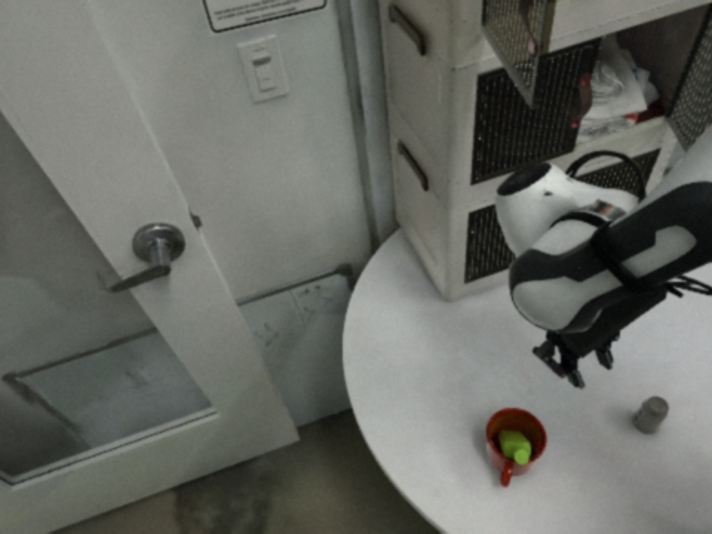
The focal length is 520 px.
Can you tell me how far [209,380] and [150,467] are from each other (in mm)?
442

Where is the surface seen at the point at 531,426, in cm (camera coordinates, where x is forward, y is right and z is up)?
(85.8, 29.0, -26.4)

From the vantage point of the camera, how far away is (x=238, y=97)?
3.187ft

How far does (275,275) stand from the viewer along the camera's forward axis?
1.344 metres

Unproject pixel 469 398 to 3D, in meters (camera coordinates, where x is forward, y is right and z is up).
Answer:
(0.964, 0.211, -0.244)

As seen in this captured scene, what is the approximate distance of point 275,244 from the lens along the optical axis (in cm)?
126.6

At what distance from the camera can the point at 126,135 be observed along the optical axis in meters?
0.793

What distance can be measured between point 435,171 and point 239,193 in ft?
1.490

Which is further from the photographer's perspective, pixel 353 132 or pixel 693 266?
pixel 353 132

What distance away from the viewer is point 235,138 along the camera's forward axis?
1031mm

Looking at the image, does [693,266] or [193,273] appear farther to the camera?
[193,273]

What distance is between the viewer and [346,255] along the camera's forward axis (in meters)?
1.378

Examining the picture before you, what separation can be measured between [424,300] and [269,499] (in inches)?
36.02

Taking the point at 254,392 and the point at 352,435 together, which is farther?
the point at 352,435

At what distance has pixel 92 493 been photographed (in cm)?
151.5

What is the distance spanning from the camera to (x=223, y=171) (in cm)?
107.5

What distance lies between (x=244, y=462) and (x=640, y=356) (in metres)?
1.243
